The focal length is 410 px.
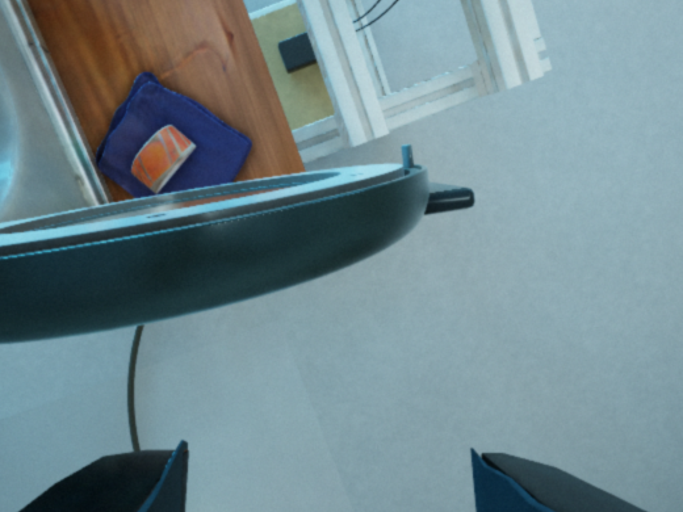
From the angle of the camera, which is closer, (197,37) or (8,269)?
(8,269)

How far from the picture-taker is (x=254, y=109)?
15.96 inches

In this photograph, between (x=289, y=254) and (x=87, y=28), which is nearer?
(x=289, y=254)

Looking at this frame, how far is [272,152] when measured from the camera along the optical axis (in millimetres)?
418

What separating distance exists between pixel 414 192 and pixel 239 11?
346 millimetres

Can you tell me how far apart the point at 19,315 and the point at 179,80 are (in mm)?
365

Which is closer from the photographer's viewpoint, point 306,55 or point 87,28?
point 87,28

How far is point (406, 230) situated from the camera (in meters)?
0.15

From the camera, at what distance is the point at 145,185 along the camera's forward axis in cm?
39.6

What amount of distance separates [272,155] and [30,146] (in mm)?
216

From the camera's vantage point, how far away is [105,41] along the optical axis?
0.37m

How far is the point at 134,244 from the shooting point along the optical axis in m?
0.09

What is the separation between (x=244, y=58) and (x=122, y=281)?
36.8cm

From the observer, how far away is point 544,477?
0.07 m

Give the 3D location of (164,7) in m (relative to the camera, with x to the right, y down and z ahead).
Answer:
(-0.178, -0.250, 0.371)

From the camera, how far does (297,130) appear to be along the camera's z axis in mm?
434

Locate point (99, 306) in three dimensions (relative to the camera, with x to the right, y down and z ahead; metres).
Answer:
(-0.059, 0.012, 0.095)
